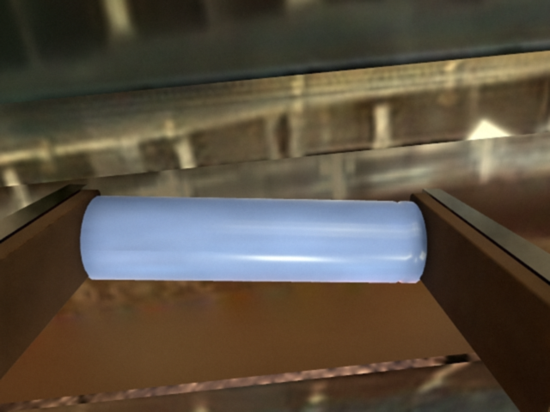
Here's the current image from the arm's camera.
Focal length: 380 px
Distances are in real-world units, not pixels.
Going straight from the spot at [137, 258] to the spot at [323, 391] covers 4.1 centimetres.
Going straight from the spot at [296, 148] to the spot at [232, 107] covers 1.6 centimetres.
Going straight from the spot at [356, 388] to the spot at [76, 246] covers 5.6 centimetres.
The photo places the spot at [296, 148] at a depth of 8.0 centimetres.
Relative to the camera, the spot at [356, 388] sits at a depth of 6.7 centimetres.
